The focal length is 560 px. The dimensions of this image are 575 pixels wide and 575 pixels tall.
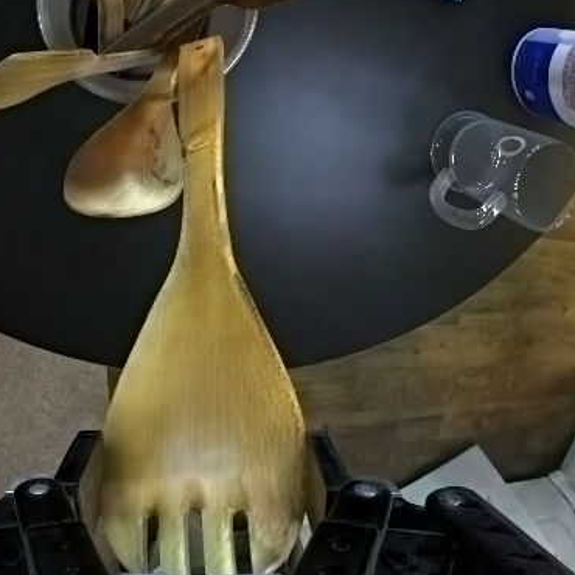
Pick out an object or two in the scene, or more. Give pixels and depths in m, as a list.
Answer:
- clear mug (507, 160): 0.482 m
- wooden fork (210, 456): 0.145 m

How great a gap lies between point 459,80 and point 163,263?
14.92 inches

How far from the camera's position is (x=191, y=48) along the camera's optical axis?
1.016ft

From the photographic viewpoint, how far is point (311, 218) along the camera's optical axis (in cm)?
59.7

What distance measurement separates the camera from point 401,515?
0.118m

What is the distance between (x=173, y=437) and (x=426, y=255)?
551 millimetres

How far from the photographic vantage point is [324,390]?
167.6 centimetres

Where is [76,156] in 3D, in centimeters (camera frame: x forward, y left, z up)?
(29.6, 11.7, 7.6)

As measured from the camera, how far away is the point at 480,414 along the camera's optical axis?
6.321ft

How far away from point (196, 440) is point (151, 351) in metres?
0.037

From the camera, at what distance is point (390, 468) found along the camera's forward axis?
75.37 inches

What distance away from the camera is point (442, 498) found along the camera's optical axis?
0.383 feet

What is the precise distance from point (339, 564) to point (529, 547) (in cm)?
4.0

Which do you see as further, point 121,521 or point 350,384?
point 350,384

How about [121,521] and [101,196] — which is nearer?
[121,521]

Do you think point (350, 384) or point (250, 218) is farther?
point (350, 384)

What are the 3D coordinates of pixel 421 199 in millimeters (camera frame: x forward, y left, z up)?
(624, -154, 100)

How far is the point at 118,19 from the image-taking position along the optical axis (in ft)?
1.270
